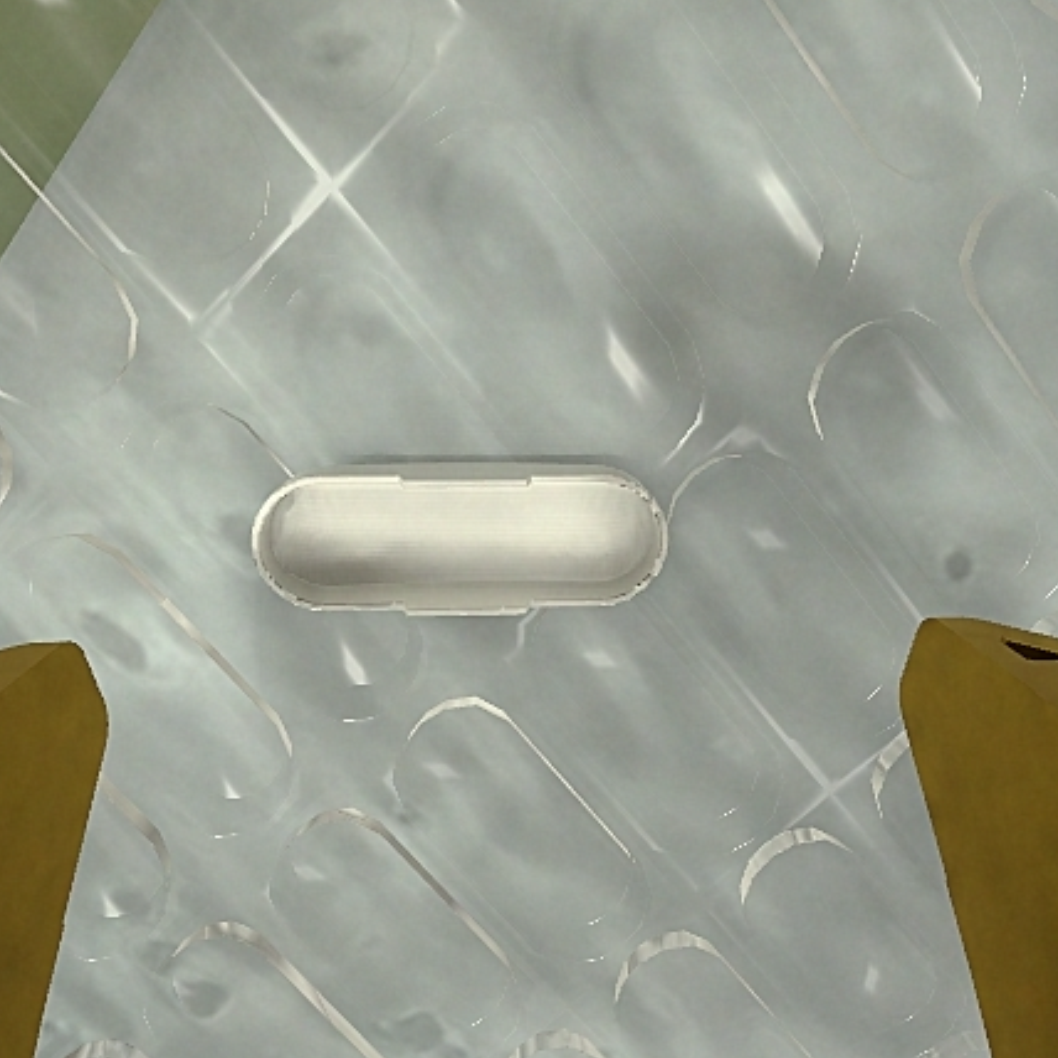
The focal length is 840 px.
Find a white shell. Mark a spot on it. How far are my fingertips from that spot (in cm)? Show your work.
Where the fingertips would meet: pixel (515, 656), depth ≈ 9.6 cm
White shell: pixel (443, 530), depth ≈ 14.8 cm
Ahead = object depth − fingertip depth = 14.8 − 9.6 = 5.2 cm
Right of the fingertips ≈ -1.6 cm
Down from the fingertips ≈ -1.3 cm
Total distance = √(ahead² + right² + down²) = √(5.2² + (-1.6)² + (-1.3)²) = 5.6 cm
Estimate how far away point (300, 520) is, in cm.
14.3
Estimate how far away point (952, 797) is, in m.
0.09
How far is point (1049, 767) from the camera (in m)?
0.07
